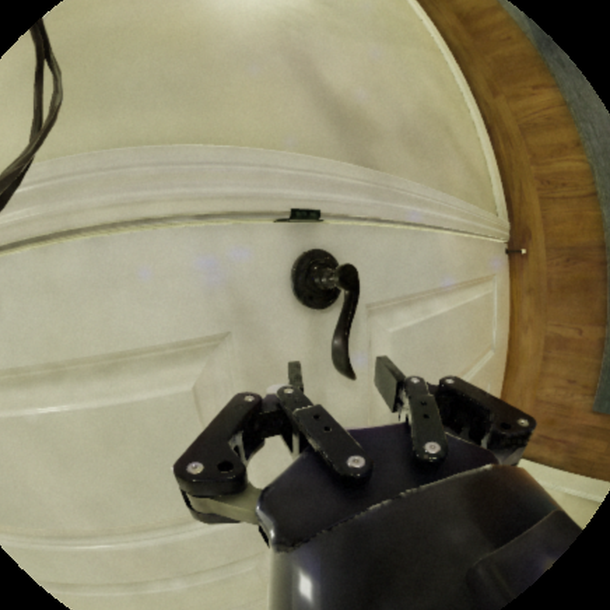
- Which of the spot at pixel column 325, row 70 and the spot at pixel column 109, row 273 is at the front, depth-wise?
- The spot at pixel column 109, row 273.
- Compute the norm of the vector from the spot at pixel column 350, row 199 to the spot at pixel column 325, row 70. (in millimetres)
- 226 millimetres.
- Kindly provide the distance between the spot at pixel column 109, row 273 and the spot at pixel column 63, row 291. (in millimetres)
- 47 millimetres.
